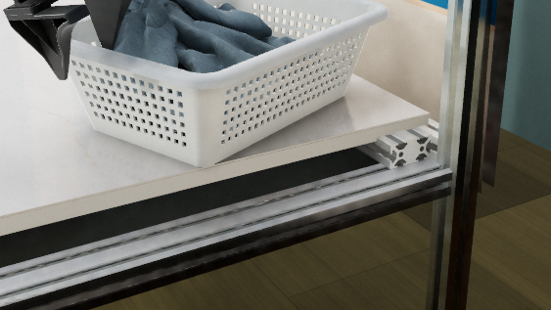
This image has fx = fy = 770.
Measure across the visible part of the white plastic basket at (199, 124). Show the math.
Real span ≈ 33.0 cm
Opposite edges: (84, 107), (367, 32)
Span in pixels = √((367 - 84)² + (107 - 32)²) = 293 px
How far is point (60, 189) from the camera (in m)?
0.722
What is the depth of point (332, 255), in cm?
204.2
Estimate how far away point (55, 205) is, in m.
0.699
